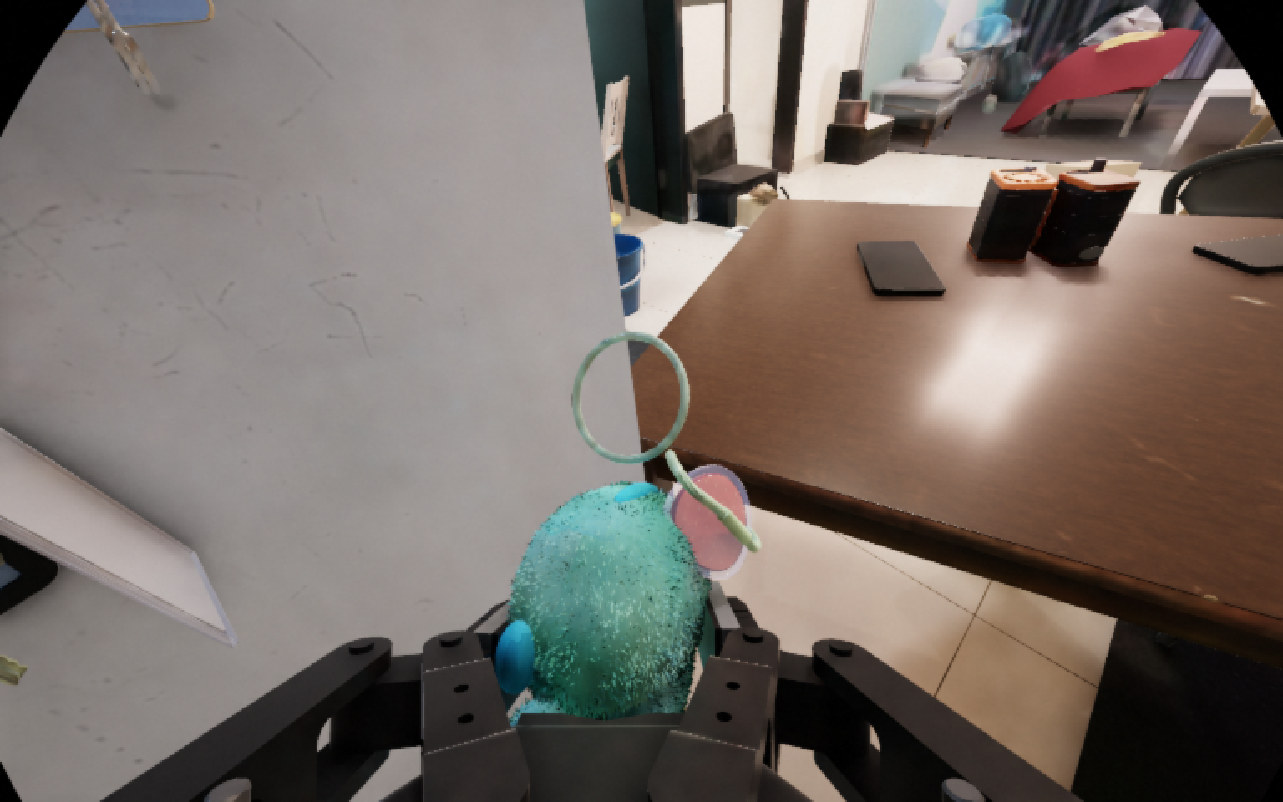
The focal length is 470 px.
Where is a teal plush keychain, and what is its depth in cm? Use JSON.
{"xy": [612, 622], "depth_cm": 10.9}
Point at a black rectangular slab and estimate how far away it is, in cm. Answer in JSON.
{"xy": [897, 263], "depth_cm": 64.5}
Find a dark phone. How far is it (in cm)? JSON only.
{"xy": [1272, 251], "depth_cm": 57.3}
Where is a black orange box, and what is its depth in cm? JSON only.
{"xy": [1023, 213], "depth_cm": 59.6}
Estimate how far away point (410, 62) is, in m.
0.18
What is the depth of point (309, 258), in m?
0.18
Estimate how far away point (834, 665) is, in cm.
9.8
